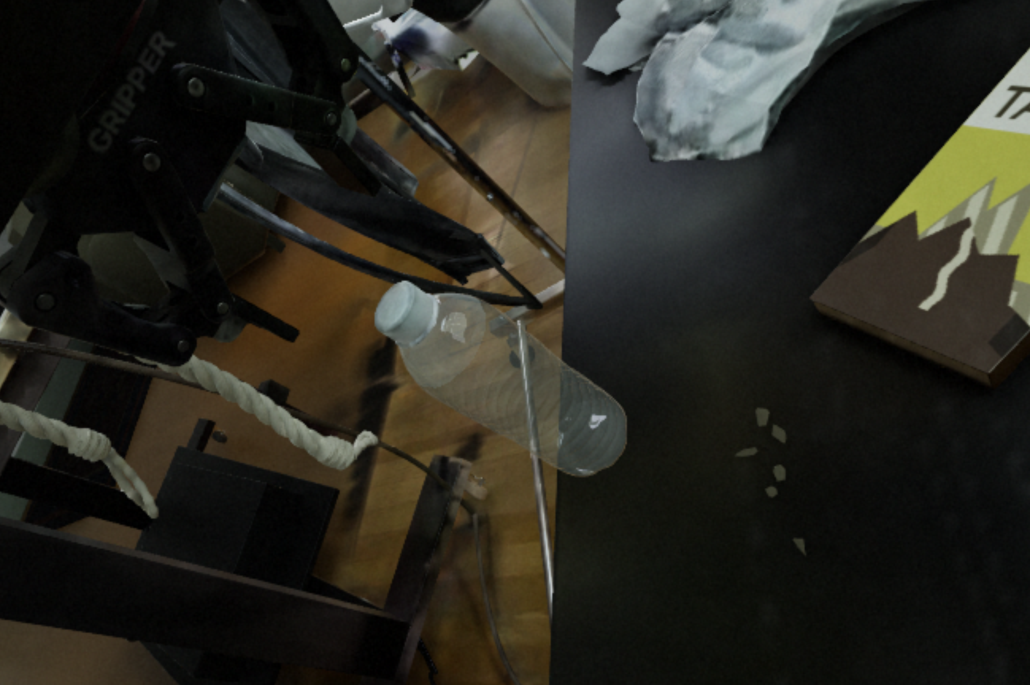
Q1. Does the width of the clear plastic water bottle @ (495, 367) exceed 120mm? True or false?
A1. false

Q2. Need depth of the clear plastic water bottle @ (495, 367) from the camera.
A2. 322mm

